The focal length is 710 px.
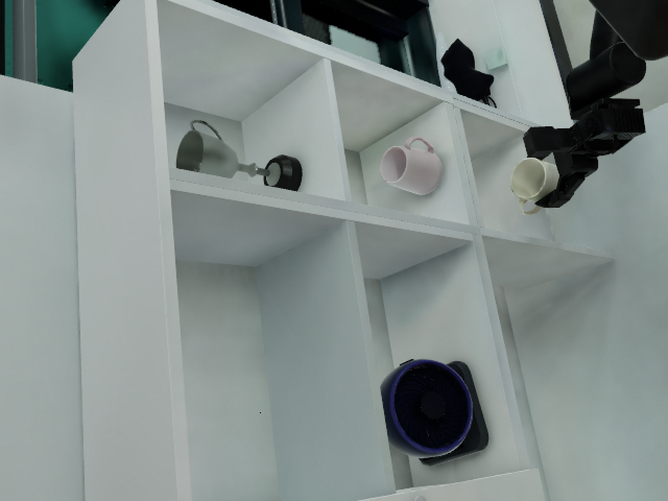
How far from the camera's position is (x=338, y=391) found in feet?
3.478

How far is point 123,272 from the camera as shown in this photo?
0.921 meters

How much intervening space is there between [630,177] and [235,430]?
1.087 metres

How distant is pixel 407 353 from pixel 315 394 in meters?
0.332

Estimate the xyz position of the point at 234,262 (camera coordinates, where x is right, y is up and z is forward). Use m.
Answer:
(-0.171, -0.021, 1.213)

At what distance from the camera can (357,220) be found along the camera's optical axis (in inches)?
43.28

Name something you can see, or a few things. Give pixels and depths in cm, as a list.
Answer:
- grey vessel (191, 148): 112.3 cm
- black cloth (471, 80): 236.5 cm
- pink mug (424, 167): 132.2 cm
- cream cup (527, 180): 144.9 cm

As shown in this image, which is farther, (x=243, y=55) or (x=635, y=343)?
(x=635, y=343)

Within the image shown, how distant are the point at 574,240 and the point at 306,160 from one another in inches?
33.38

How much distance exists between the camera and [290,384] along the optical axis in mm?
1147

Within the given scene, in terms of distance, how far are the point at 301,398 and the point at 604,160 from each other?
1.007 meters

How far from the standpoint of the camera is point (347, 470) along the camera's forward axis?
1.030m

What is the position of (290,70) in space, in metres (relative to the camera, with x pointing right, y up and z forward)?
(-0.073, 0.305, 1.197)

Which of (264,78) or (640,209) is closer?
(264,78)

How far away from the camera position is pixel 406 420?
1177 mm

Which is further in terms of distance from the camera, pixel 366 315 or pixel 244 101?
pixel 244 101

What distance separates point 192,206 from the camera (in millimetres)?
948

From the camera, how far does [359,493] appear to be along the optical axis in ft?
3.302
